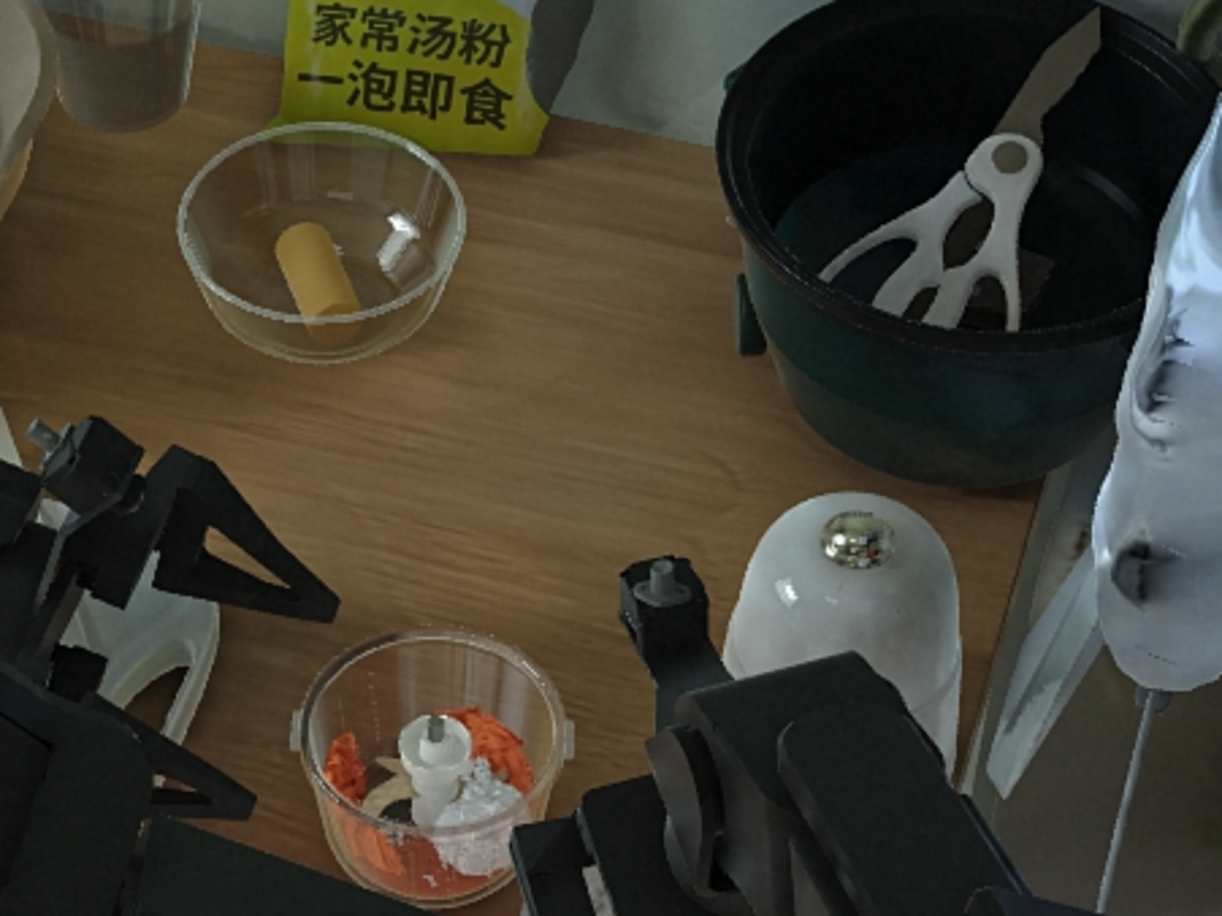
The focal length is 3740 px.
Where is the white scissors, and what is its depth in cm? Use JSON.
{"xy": [1014, 174], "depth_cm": 155.3}
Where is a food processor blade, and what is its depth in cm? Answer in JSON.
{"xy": [415, 773], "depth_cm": 141.6}
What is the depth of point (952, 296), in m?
1.542
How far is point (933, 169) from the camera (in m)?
1.626
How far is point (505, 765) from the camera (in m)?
1.444
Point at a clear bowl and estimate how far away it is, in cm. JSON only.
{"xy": [405, 220], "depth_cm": 165.4}
